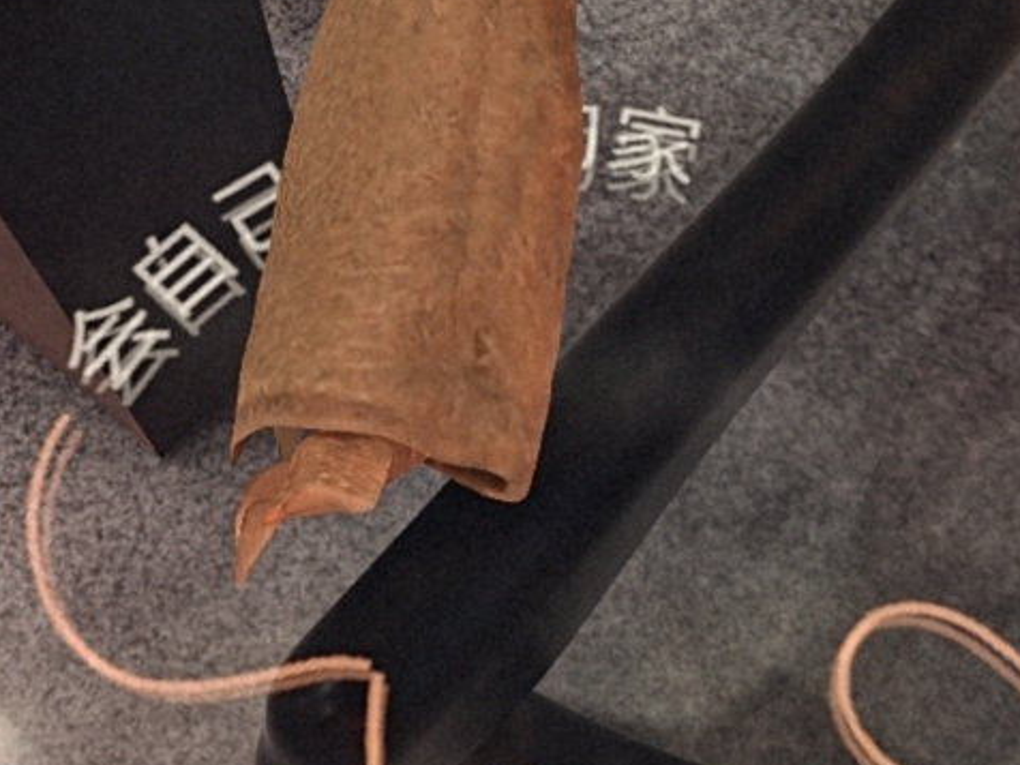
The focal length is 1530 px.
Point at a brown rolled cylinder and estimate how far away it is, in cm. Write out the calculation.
Location: (481, 93)
Endpoints: (278, 187), (571, 236)
Apparent size = sqrt((571 - 278)^2 + (236 - 187)^2) = 297 px
Physical size ≈ 7.9 cm
Depth = focal length * physical size / apparent size = 1530 * 7.9 / 297 = 40.7 cm
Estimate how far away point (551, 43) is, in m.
0.40
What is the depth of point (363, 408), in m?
0.37
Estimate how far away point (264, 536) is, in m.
0.38
